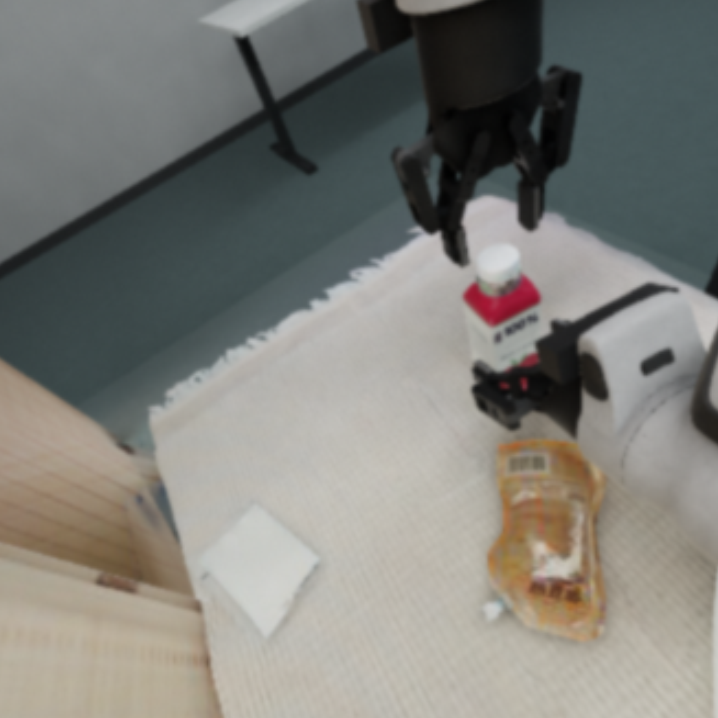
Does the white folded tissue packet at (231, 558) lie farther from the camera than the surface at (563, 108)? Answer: yep
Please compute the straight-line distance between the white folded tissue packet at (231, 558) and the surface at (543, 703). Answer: 354mm
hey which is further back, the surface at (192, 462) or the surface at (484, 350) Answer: the surface at (192, 462)
